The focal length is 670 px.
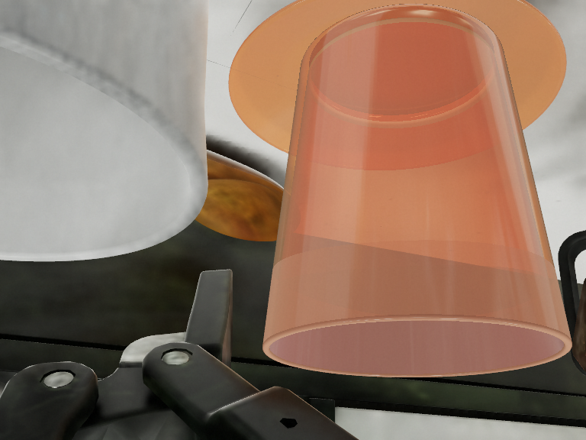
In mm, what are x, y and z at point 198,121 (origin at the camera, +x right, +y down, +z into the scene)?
(-13, -13, 90)

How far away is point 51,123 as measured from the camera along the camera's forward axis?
0.429ft

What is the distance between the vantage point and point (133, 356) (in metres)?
0.13

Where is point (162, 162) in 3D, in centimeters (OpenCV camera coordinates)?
(-2.2, -1.0, 11.4)

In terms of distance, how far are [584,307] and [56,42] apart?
0.14 metres

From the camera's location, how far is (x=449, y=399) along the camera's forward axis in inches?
12.69

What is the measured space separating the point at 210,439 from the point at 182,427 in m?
0.02

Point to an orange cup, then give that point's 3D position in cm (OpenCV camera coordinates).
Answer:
(412,281), at (2.4, 1.2, 13.7)

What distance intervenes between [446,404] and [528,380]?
60 millimetres

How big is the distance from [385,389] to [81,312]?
0.14 m

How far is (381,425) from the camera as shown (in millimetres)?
301

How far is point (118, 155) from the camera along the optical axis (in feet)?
0.41

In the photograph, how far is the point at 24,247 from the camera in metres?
0.12

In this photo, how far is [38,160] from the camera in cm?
12.8

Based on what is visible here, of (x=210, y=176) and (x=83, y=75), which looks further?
(x=210, y=176)

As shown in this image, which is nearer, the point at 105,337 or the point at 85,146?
the point at 85,146

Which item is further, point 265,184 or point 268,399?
point 265,184

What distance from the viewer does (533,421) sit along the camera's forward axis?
0.36 m
